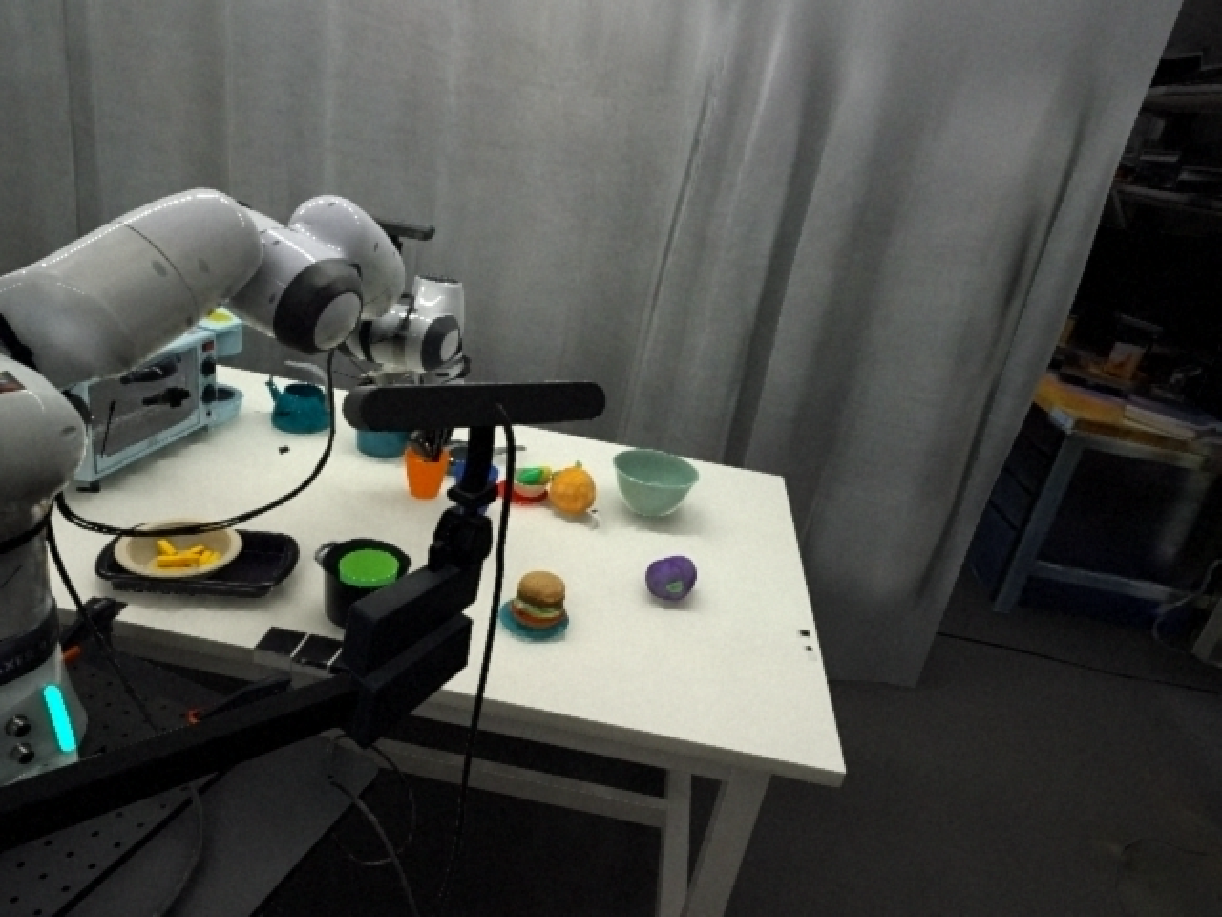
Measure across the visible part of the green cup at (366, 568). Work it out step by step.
True size ≈ 7.6 cm
Edges: (339, 568), (396, 568)
Size in the image = 396 - 339 = 57 px
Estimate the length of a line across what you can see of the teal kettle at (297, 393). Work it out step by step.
True size ≈ 14.1 cm
Edges: (297, 362), (297, 433)
Size in the image = 433 - 362 = 71 px
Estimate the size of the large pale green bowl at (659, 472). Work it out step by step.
True size ≈ 15.9 cm
Edges: (617, 483), (696, 483)
Size in the image = 696 - 617 = 79 px
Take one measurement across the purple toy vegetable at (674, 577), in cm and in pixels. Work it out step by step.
True size ≈ 8.3 cm
Edges: (645, 577), (696, 577)
Size in the image = 696 - 645 = 51 px
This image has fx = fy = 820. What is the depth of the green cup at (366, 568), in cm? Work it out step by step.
Distance from the camera = focal length * true size / size in the image = 820 * 7.6 / 57 = 109.3 cm
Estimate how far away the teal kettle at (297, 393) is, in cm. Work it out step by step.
Distance from the camera = focal length * true size / size in the image = 820 * 14.1 / 71 = 162.8 cm
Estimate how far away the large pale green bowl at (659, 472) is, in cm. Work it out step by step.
Distance from the camera = focal length * true size / size in the image = 820 * 15.9 / 79 = 165.0 cm
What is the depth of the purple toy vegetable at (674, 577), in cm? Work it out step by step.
Distance from the camera = focal length * true size / size in the image = 820 * 8.3 / 51 = 133.5 cm
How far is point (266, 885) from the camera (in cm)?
73.9
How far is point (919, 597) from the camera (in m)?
2.418
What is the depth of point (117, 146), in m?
1.920
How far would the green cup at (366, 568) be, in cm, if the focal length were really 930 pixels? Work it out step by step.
Distance from the camera = focal length * true size / size in the image = 930 * 7.6 / 57 = 124.0 cm
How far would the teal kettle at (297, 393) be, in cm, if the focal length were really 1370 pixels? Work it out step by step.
Distance from the camera = focal length * true size / size in the image = 1370 * 14.1 / 71 = 272.1 cm
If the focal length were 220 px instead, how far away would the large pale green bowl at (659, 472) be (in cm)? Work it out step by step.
Distance from the camera = focal length * true size / size in the image = 220 * 15.9 / 79 = 44.3 cm
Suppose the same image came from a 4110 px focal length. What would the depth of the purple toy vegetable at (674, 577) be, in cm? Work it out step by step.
Distance from the camera = focal length * true size / size in the image = 4110 * 8.3 / 51 = 668.9 cm
